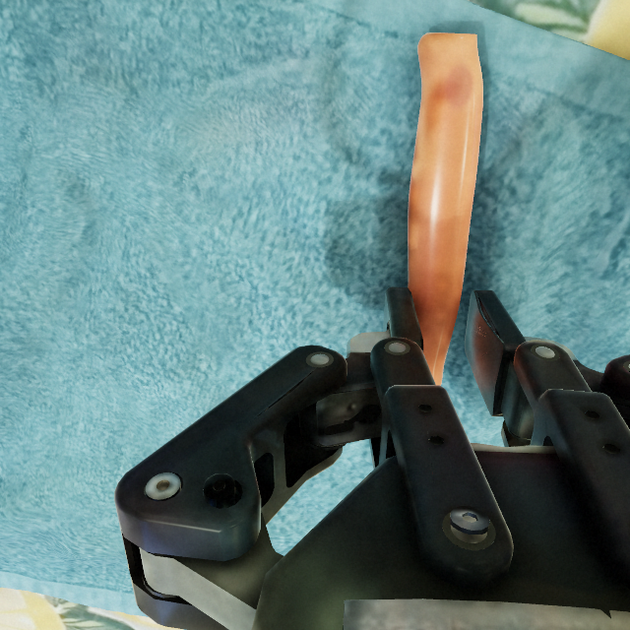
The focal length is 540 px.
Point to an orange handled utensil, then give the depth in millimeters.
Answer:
(442,197), 147 millimeters

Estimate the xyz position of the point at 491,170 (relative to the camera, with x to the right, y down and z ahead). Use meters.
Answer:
(0.052, -0.043, 0.160)

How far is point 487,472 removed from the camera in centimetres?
9.2

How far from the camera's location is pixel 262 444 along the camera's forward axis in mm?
103

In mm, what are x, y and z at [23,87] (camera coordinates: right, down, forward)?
(-86, -67, 159)

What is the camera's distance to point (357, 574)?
7.3cm

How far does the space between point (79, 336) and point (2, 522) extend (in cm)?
9.6

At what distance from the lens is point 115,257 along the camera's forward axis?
0.180m

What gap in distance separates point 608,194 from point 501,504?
12.0 centimetres

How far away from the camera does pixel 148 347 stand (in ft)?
0.639

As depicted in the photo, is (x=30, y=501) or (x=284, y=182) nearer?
(x=284, y=182)

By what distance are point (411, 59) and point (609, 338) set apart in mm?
112

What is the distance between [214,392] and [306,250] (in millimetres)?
67

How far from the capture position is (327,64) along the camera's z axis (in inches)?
5.96

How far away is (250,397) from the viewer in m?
0.109

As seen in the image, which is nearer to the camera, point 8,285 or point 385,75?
point 385,75

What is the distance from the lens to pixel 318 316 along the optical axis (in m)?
0.184

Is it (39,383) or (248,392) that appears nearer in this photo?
(248,392)
